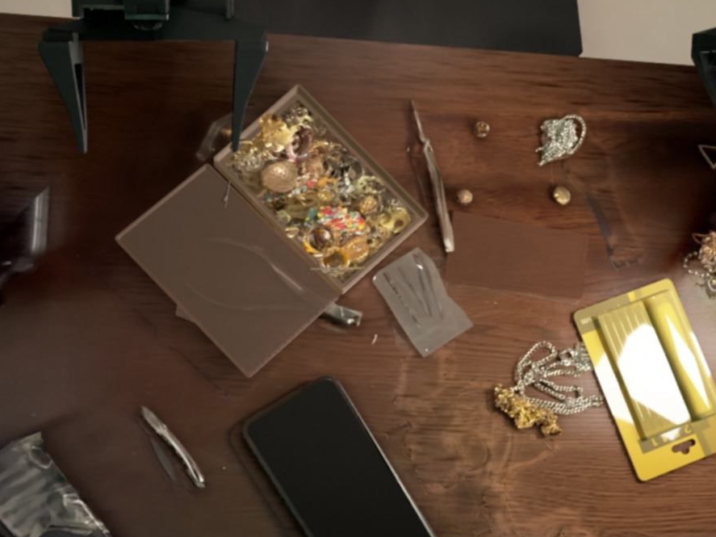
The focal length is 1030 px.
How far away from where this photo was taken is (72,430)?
2.422ft

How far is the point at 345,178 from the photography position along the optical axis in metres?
0.78

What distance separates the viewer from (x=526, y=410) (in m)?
0.77

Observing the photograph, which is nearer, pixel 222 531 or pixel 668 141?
pixel 222 531

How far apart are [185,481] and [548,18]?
0.93 meters

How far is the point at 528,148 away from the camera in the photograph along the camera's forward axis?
0.82m

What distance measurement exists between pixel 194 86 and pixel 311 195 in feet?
0.43

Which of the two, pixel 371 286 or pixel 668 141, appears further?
pixel 668 141

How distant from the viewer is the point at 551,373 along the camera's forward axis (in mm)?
787

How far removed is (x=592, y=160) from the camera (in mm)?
828

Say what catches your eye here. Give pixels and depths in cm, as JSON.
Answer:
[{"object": "long flat packet", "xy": [39, 519], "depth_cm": 70.5}, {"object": "flat rectangular plate", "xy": [474, 262], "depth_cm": 79.6}, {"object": "large steel tweezers", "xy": [441, 204], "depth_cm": 79.5}, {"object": "jewellery box", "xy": [261, 294], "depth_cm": 76.4}]

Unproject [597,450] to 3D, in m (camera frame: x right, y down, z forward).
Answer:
(0.182, 0.138, 0.784)

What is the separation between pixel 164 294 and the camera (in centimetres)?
76.5

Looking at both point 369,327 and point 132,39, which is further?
point 369,327

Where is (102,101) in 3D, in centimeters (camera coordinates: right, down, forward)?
(-19.6, -12.8, 78.7)

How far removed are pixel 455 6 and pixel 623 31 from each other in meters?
0.42

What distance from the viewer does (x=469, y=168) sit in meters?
0.81

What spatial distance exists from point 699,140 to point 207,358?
432 millimetres
